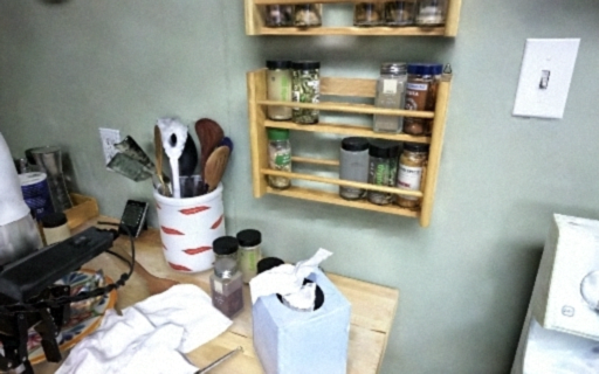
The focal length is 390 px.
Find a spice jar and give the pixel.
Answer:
[385,171]

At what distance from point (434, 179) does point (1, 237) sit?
1.893 ft

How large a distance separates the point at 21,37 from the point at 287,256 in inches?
33.74

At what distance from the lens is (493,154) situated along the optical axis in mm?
637

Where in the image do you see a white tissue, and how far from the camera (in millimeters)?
[263, 283], 577 millimeters

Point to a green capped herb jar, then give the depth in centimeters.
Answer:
(282, 150), 70.8 centimeters

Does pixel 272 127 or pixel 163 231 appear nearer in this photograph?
pixel 272 127

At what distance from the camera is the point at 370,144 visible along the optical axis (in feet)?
2.13

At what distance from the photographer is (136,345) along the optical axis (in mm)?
593

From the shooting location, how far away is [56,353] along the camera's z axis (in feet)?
1.82

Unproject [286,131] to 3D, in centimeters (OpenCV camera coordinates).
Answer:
(-2.4, -10.0, 70.1)

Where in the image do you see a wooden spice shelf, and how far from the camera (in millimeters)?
(256, 132), 684 millimeters

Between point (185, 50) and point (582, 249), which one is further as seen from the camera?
point (185, 50)

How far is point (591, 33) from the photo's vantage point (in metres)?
0.53

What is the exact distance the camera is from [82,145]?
40.24 inches

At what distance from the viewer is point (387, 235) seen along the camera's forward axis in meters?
0.76

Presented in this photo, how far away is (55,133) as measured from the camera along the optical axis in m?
1.05

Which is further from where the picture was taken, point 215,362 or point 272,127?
point 272,127

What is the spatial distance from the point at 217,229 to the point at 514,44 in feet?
2.07

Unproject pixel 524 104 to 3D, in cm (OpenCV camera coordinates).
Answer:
(34.2, -12.5, 58.9)

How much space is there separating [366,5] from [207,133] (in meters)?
0.43
